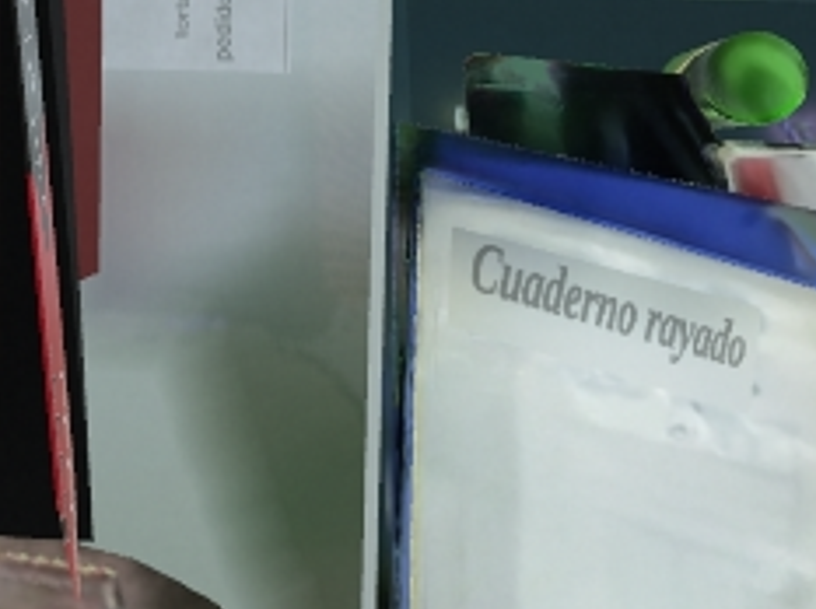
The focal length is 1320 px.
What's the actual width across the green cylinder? ~27 millimeters
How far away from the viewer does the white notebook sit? ~305 millimeters
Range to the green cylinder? ~320 millimeters
